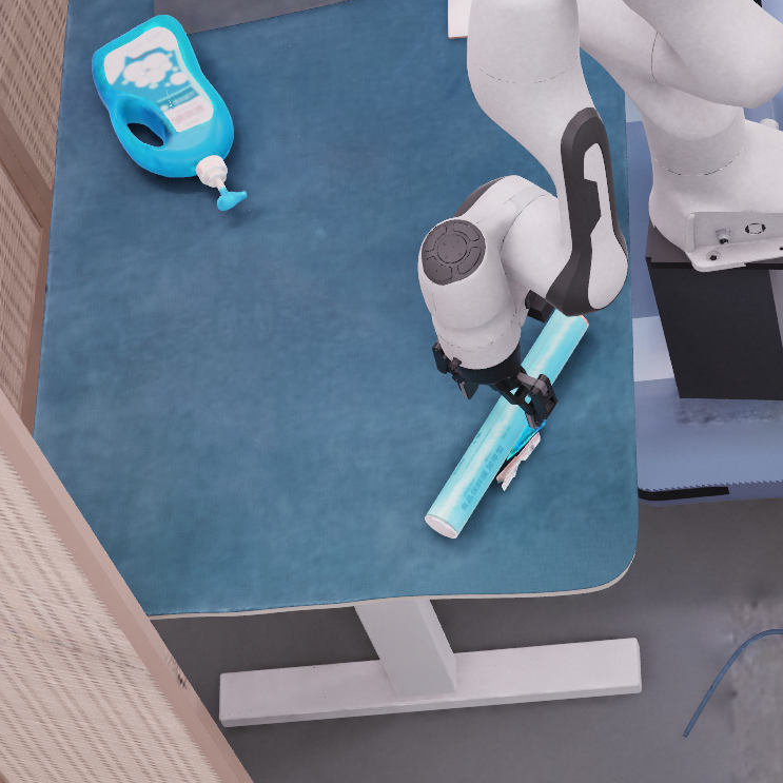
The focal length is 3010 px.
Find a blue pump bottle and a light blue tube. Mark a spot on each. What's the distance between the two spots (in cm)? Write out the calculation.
Blue pump bottle: pixel (161, 97), depth ≈ 365.7 cm
Light blue tube: pixel (453, 495), depth ≈ 332.4 cm
Difference across the image ≈ 58.3 cm
Depth difference = 365.7 − 332.4 = 33.3 cm
Total distance = √(difference across the image² + depth difference²) = √(58.3² + 33.3²) = 67.1 cm
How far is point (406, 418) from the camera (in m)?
3.434
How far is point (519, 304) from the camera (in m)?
3.190
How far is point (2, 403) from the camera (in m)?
2.834
